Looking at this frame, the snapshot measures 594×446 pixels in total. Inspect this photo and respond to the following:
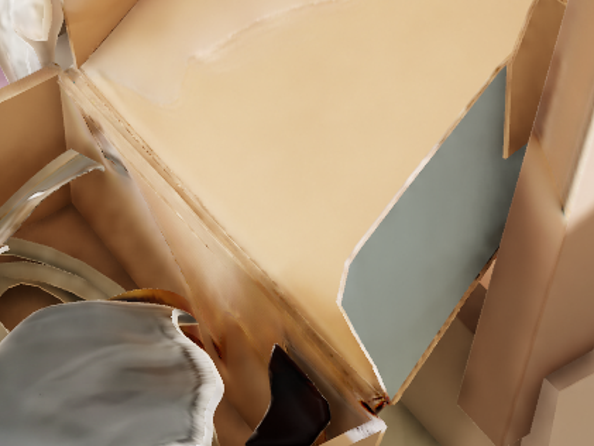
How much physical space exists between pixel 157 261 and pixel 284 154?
0.347 ft

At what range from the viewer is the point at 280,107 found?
68.88 inches

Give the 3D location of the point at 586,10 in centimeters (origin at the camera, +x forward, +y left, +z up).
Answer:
(151.7, -11.8, 8.7)

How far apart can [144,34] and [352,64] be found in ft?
0.381

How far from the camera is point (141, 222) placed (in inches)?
71.05

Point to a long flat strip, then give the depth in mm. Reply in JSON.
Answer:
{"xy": [6, 216], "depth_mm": 1778}

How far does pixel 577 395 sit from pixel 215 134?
0.704ft

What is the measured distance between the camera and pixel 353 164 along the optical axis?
1.724 m

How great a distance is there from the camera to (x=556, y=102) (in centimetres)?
156.4

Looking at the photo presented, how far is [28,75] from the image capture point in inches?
71.02

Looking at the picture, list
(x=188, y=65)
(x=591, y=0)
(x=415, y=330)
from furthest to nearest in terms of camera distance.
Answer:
(x=188, y=65)
(x=415, y=330)
(x=591, y=0)

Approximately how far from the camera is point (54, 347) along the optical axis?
165.6 centimetres

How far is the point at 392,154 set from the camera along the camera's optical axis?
171.6 centimetres

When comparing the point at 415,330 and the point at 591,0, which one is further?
the point at 415,330

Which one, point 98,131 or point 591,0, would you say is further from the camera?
point 98,131

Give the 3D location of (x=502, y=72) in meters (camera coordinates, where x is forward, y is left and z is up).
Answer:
(1.589, -0.088, 0.064)

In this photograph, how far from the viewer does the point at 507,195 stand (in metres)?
1.651

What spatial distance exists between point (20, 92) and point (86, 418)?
24.0 cm

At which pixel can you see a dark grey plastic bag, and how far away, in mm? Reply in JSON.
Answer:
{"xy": [58, 410], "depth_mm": 1621}
